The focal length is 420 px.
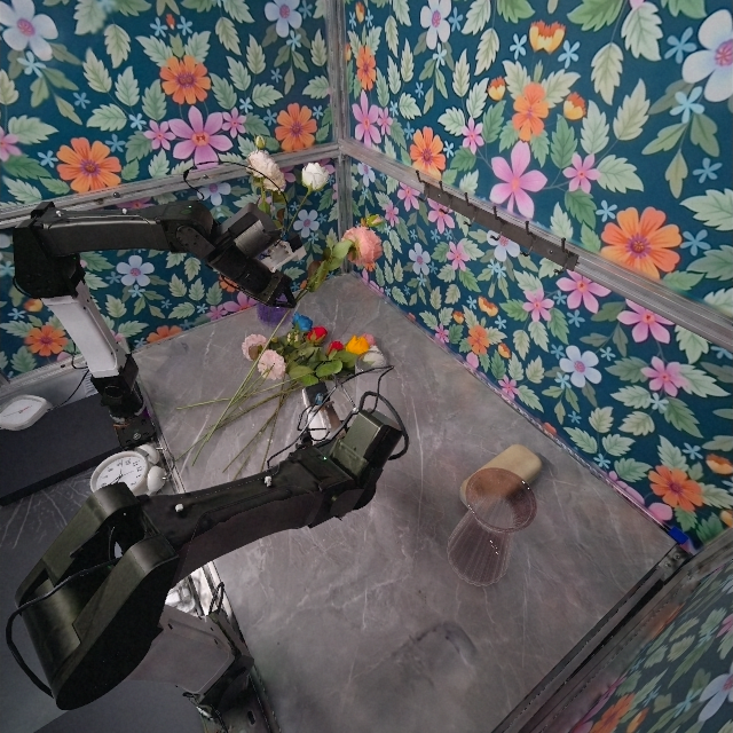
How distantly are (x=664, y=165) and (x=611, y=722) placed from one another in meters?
0.728

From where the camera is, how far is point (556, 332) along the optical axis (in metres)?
0.850

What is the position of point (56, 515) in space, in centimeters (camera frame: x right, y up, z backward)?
(-60.1, -29.0, -81.0)

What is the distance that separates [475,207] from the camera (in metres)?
0.841

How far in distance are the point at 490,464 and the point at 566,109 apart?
621 mm

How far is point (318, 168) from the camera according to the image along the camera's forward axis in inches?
36.42

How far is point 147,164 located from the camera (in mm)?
980

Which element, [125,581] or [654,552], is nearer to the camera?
[125,581]

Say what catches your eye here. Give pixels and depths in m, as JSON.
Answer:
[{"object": "ribbed glass vase", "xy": [505, 496], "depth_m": 0.630}, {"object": "pink peony spray", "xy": [359, 245], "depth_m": 0.857}]

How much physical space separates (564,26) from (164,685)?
1103mm

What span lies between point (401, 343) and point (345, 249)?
378 millimetres

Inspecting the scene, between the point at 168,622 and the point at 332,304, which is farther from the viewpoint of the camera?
the point at 332,304

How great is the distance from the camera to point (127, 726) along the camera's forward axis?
1.849ft

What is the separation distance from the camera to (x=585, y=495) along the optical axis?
0.824m

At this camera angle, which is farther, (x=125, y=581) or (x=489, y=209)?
(x=489, y=209)

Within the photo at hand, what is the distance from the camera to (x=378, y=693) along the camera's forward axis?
605 mm

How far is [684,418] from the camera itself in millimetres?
696

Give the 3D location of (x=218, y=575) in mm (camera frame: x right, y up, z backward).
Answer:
(-257, -362, -723)
